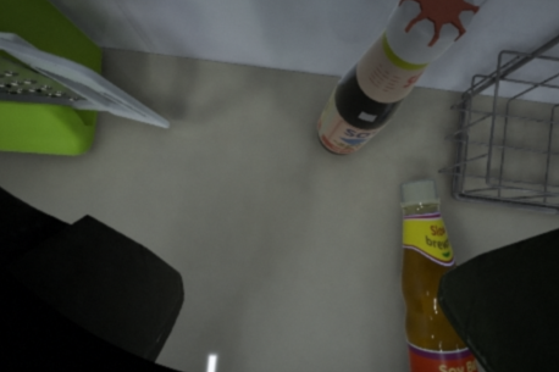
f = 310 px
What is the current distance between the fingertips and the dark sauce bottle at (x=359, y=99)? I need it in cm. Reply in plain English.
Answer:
From the fingertips, the distance to the dark sauce bottle at (x=359, y=99) comes to 12.8 cm.
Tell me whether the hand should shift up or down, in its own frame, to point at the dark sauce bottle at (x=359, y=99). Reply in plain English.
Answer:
In the gripper frame, pointing straight at the dark sauce bottle at (x=359, y=99) requires the gripper to move up.
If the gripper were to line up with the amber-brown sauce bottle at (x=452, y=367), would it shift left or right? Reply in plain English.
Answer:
For alignment with the amber-brown sauce bottle at (x=452, y=367), the direction of travel is right.
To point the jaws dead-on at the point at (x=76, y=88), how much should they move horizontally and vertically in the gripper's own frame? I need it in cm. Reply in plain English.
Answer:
The sideways and vertical offset from the gripper's axis to the point at (x=76, y=88) is 15.5 cm left and 5.7 cm up.
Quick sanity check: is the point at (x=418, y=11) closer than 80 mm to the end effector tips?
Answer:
No.
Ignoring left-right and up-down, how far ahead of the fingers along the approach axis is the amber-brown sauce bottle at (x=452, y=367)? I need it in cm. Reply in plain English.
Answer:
Measured along the approach axis, the fingertips are short of the amber-brown sauce bottle at (x=452, y=367) by 10.2 cm.
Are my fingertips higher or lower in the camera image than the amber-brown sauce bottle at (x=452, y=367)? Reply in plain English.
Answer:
The fingertips are higher in the camera image.
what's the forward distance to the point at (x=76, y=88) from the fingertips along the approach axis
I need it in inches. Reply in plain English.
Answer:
In the gripper's forward direction, the gap from the tips to the point at (x=76, y=88) measures 5.7 in.
